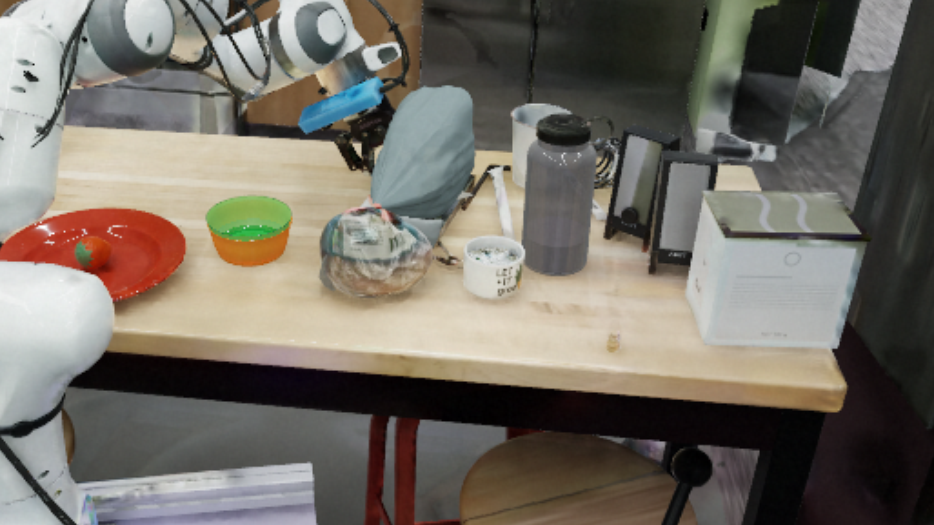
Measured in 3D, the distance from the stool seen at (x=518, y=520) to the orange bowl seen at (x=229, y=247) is 1.8 feet.
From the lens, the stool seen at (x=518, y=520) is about 4.7 feet away.
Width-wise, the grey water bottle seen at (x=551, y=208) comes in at 0.3 feet.
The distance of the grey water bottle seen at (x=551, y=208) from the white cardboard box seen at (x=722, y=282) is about 0.8 feet.
